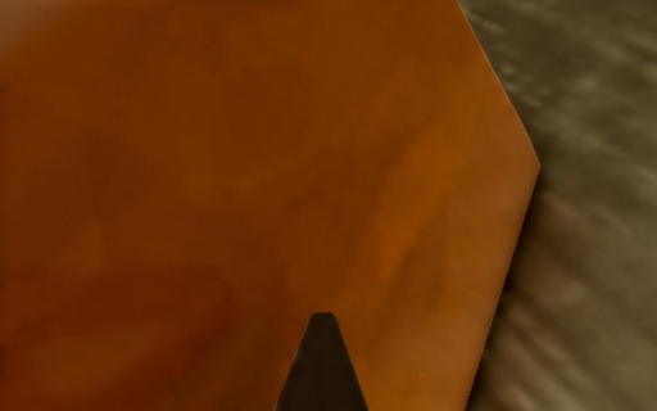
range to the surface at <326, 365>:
8 cm
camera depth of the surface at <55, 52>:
7 cm
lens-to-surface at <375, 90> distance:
13 cm
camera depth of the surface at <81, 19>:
7 cm
